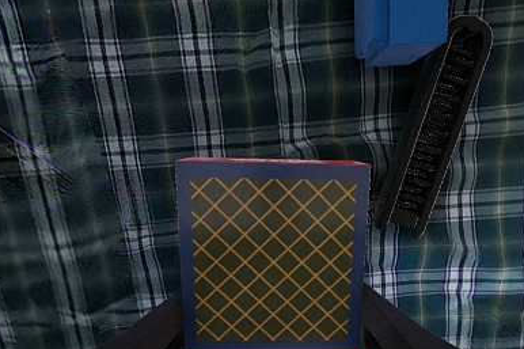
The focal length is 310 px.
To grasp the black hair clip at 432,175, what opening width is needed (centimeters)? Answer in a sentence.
Side to side, the width of the black hair clip at 432,175 is about 2.3 cm.
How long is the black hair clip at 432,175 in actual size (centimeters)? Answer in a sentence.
Judging from the image, the black hair clip at 432,175 is about 8.7 cm long.
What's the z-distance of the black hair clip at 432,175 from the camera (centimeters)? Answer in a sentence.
The distance from the camera to the black hair clip at 432,175 is 13.3 cm.
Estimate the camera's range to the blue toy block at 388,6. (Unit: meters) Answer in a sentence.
The blue toy block at 388,6 appears at a camera distance of 0.100 m.
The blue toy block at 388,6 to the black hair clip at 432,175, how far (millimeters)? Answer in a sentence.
Measured in 3D, the distance from the blue toy block at 388,6 to the black hair clip at 432,175 is 69 mm.
